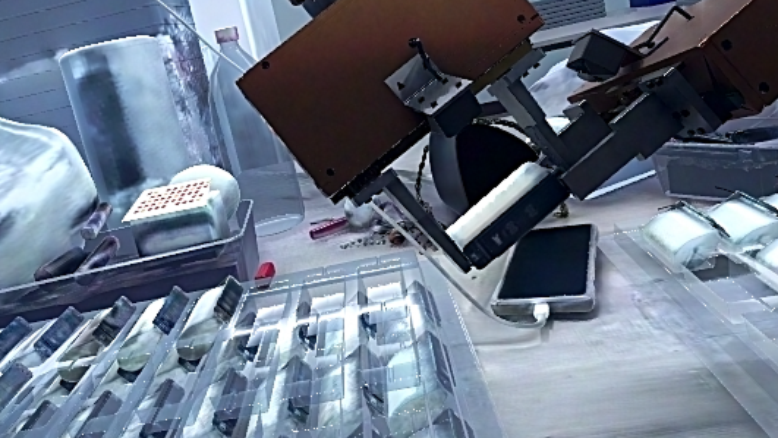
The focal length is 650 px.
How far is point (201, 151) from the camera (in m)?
1.058
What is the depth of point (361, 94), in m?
0.354
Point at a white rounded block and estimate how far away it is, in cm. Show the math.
Location: (498, 224)
Endpoints: (463, 252), (562, 166)
Span in the image = sqrt((562 - 463)**2 + (252 - 166)**2) = 131 px
Physical span ~ 7.2 cm
Depth = focal length * physical span / span in the image = 650 * 7.2 / 131 = 35.7 cm
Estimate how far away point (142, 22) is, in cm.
98.4
